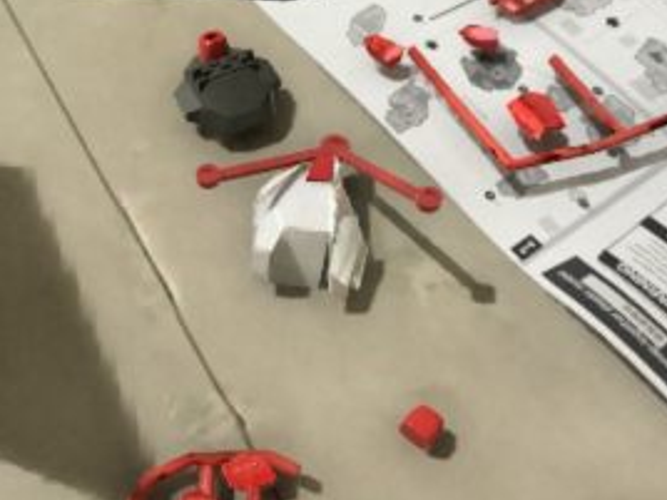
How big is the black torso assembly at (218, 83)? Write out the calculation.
True span: about 2.5 cm
Opposite edges: (187, 68), (273, 111)
Apparent span = sqrt((273 - 187)^2 + (111 - 68)^2) = 96 px
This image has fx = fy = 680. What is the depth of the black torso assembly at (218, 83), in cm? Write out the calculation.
Depth = focal length * true span / apparent span = 680 * 2.5 / 96 = 17.7 cm
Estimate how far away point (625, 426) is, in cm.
14.5
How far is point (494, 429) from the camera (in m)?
0.145
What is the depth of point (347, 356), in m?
0.152
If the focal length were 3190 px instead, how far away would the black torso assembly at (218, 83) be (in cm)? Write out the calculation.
Depth = focal length * true span / apparent span = 3190 * 2.5 / 96 = 83.1 cm
